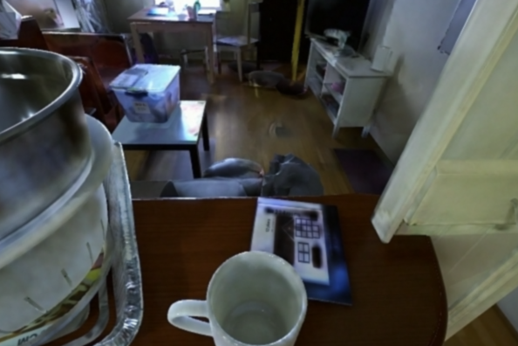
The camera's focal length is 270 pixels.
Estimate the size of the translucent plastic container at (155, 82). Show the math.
Physical size ≈ 46.7 cm
Opposite edges: (115, 92), (179, 94)
Size in the image = sqrt((179 - 115)^2 + (94 - 92)^2) = 64 px
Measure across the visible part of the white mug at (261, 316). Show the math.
Physical size ≈ 8.1 cm
Opposite edges: (211, 279), (294, 341)
Size in the image = sqrt((294 - 211)^2 + (341 - 279)^2) = 104 px
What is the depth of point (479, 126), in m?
0.281
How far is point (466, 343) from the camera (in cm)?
127.2
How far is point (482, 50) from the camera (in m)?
0.228
